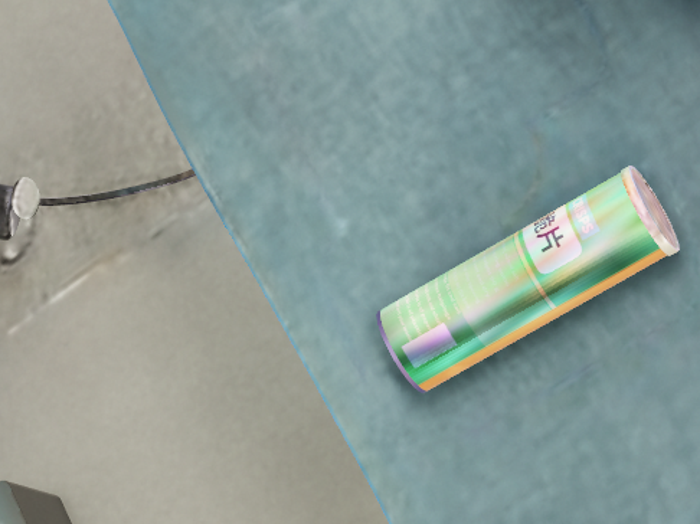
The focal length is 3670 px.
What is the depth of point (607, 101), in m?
2.640
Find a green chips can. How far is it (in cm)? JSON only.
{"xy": [425, 347], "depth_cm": 258.1}
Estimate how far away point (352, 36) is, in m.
2.711
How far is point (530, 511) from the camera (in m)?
2.601
